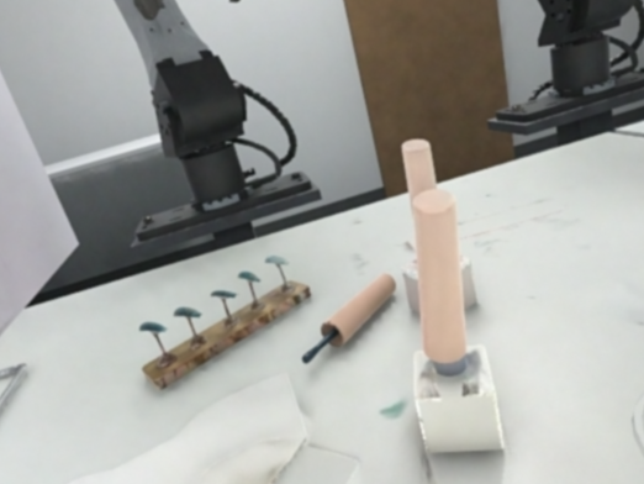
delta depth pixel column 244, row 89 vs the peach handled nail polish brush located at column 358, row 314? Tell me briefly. Roughly 275 millimeters farther from the camera.
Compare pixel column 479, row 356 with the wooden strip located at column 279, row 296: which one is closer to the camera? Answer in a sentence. Pixel column 479, row 356 is nearer the lens.
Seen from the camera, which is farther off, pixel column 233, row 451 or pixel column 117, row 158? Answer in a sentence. Pixel column 117, row 158 is farther.
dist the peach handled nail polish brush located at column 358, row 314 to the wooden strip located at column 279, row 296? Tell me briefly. Approximately 72 millimeters.
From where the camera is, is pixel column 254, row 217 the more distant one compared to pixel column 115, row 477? Yes
